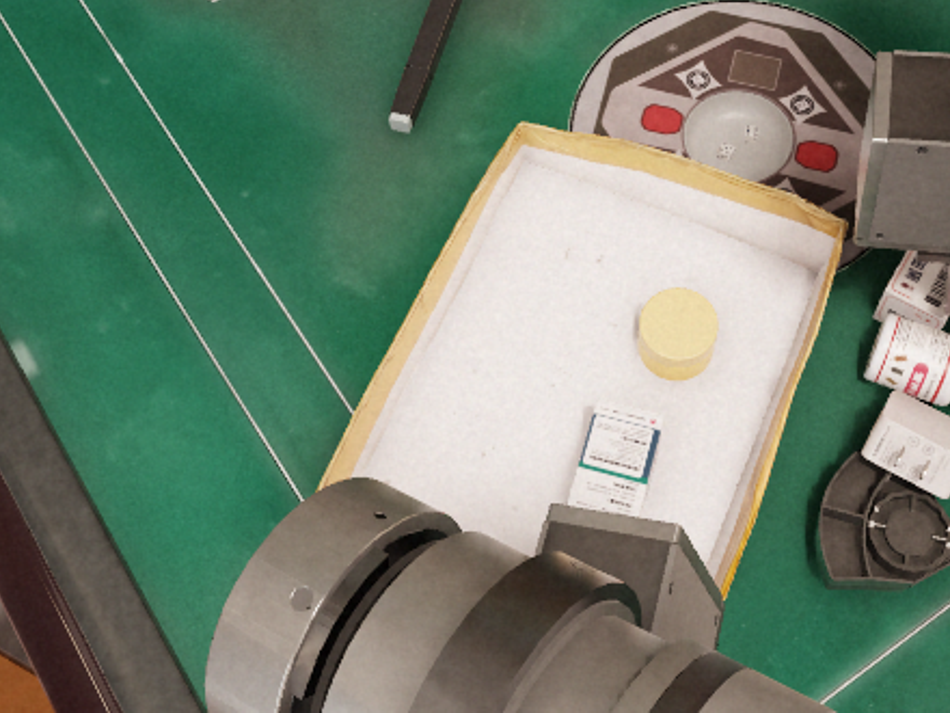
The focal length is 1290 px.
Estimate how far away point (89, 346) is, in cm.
70.0
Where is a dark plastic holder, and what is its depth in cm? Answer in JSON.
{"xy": [877, 508], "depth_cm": 61.8}
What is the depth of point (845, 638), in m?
0.619
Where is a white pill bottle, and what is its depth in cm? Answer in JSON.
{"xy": [946, 361], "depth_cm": 64.1}
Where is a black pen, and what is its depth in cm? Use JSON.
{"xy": [439, 3], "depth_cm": 77.5}
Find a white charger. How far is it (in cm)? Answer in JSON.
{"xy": [933, 439], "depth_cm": 60.9}
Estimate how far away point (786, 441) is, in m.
0.663
